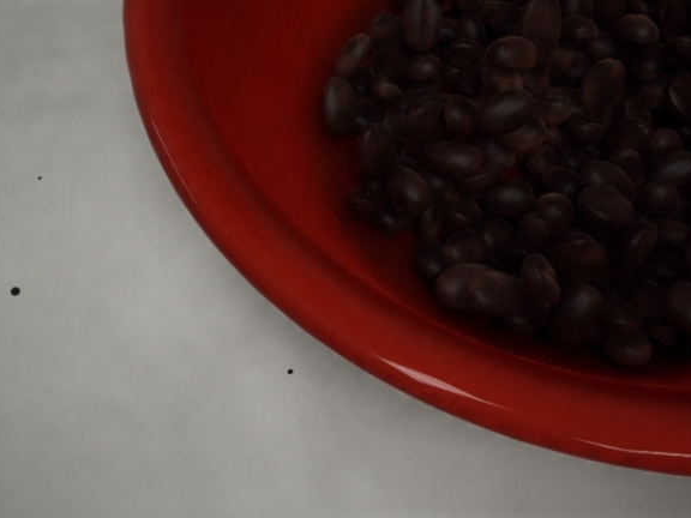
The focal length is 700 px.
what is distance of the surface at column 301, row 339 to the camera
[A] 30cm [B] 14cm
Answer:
[B] 14cm
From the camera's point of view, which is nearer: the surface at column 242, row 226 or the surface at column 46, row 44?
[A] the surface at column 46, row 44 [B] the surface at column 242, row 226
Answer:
[B] the surface at column 242, row 226
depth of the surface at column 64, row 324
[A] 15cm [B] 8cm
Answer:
[A] 15cm
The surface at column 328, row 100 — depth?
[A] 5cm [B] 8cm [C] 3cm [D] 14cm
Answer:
[D] 14cm
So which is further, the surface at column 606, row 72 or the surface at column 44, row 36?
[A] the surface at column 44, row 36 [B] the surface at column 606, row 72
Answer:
[A] the surface at column 44, row 36
